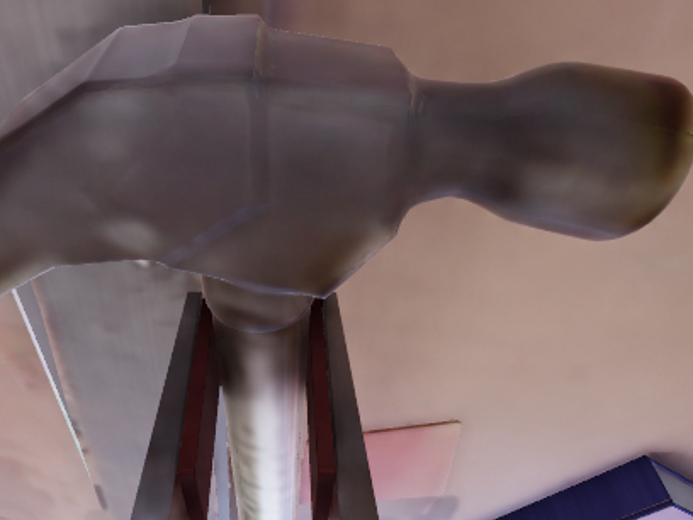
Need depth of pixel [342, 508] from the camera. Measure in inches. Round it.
3 inches
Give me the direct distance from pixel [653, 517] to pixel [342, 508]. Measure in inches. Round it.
11 inches
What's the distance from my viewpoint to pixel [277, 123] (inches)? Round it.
3 inches
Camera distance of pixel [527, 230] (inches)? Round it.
8 inches
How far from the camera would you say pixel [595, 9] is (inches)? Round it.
6 inches
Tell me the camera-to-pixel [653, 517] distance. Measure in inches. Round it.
12 inches
